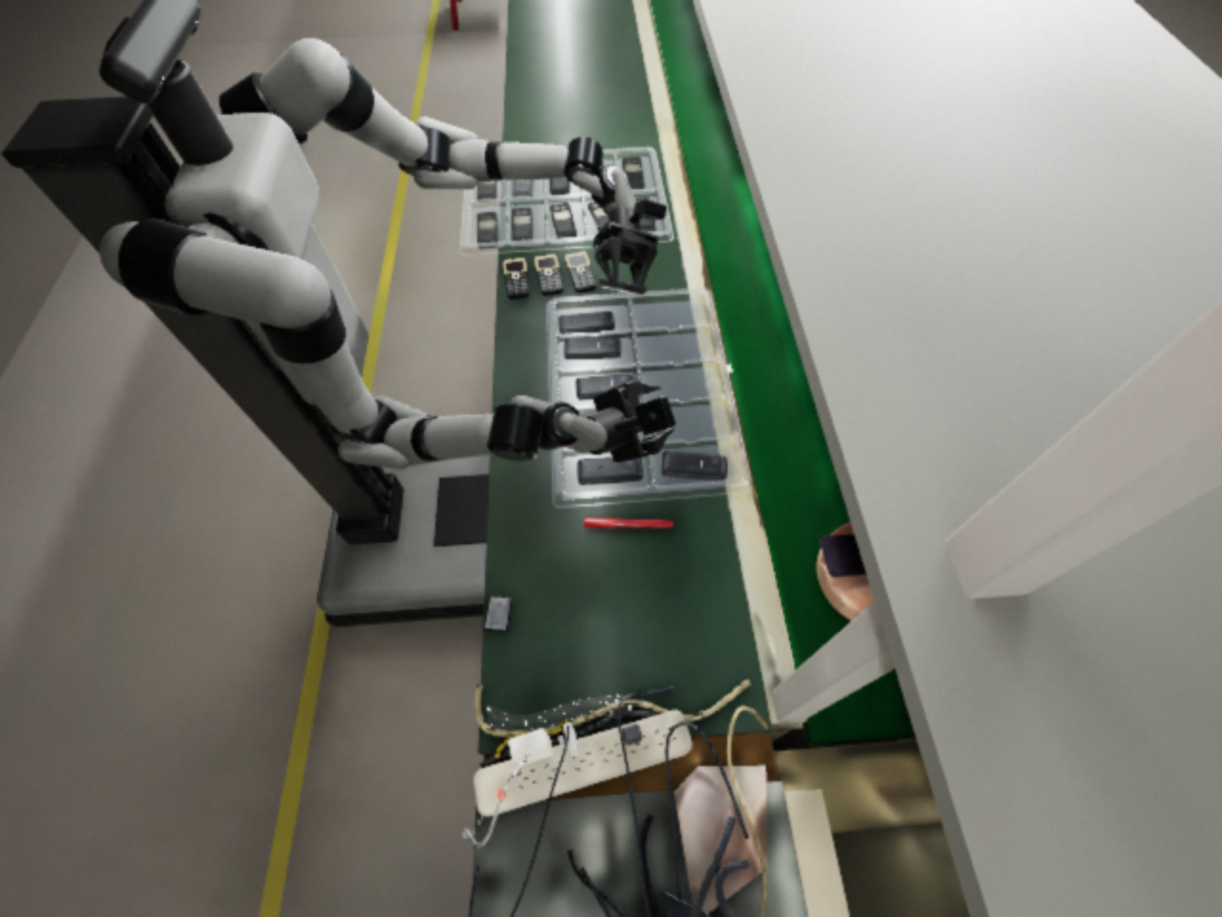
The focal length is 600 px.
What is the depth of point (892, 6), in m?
0.77
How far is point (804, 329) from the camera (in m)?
0.49
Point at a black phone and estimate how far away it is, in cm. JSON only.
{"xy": [583, 352], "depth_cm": 113.5}
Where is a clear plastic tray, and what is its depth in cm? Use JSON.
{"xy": [674, 344], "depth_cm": 116.1}
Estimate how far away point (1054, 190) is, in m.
0.57
